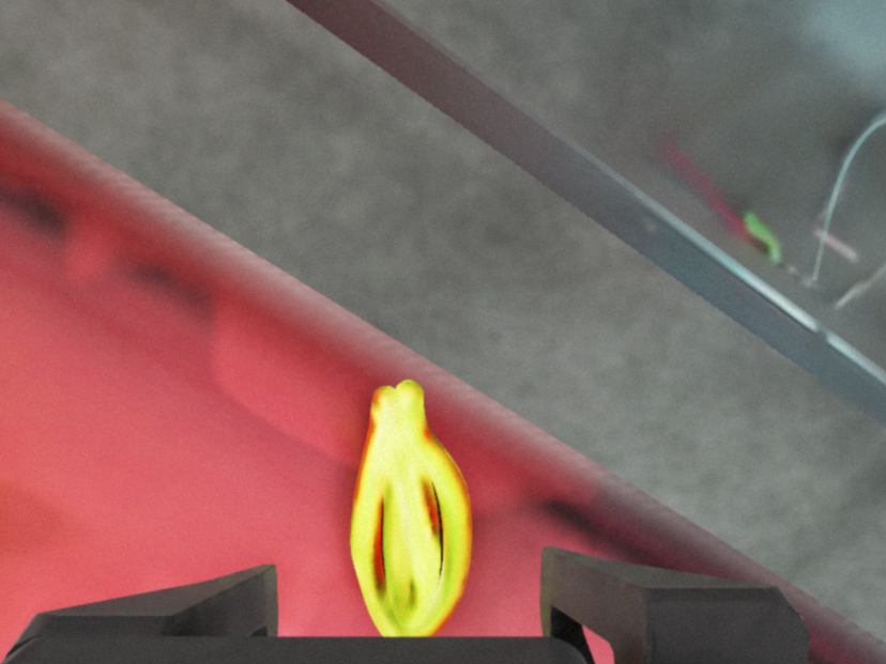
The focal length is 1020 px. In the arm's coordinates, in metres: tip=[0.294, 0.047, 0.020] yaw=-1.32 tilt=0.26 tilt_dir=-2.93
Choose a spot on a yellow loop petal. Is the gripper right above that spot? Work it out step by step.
Yellow loop petal: at (408, 518)
Spot straight below the gripper: (410, 508)
Error right in the image ≈ -0.001 m
Error up in the image ≈ -0.005 m
Image right, in the arm's axes = (cos(yaw), sin(yaw)) = (cos(-1.32), sin(-1.32)) = (0.248, -0.969)
Image up, in the arm's axes = (-sin(yaw), cos(yaw)) = (0.969, 0.248)
Move = error right × image right + error up × image up = -0.001 × (0.248, -0.969) + (-0.005) × (0.969, 0.248) = (-0.005, 0.000) m
Goal = tip + move = (0.294, 0.047) + (-0.005, 0.000) = (0.289, 0.047) m
Distance to move = √((-0.005)² + 0.000²) = 0.005 m
Lined up (within 0.02 m)? 0.005 < 0.02, so yes
